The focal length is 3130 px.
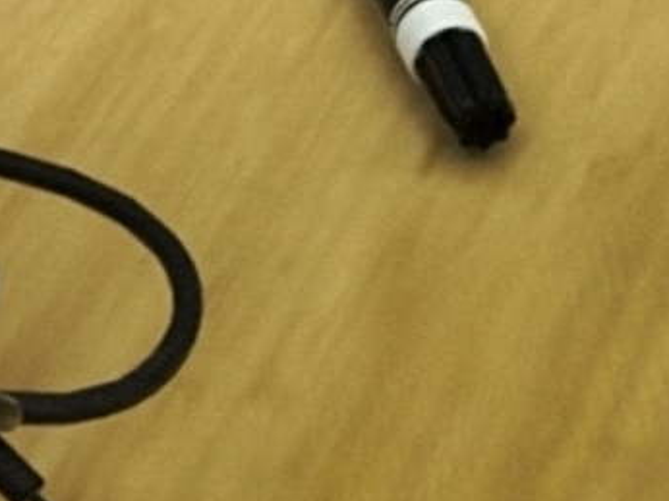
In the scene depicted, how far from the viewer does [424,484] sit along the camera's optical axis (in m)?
0.60

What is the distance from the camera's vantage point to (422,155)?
0.69m

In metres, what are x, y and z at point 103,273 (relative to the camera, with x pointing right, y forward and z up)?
(-0.048, 0.657, -0.005)

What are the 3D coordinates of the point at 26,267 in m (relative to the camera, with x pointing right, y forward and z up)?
(-0.065, 0.659, -0.004)

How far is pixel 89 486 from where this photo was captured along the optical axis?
60.6 centimetres

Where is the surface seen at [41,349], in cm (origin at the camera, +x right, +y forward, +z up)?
(-6.0, 63.9, -2.0)

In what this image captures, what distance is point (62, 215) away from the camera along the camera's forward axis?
673 mm

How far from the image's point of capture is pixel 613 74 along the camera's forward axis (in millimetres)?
708

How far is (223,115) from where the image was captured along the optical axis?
0.70 metres

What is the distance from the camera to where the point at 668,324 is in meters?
0.64

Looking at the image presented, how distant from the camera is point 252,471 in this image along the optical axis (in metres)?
0.61

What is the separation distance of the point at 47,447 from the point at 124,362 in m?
0.03

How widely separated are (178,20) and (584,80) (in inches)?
3.80

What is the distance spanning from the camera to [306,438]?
61.5cm
